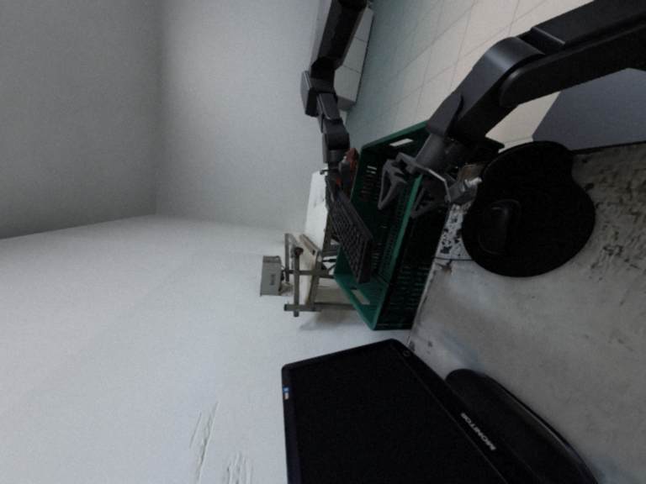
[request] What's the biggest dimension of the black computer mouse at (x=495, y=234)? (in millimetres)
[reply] 103 mm
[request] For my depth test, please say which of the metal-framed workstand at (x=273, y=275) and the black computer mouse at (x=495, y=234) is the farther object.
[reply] the metal-framed workstand
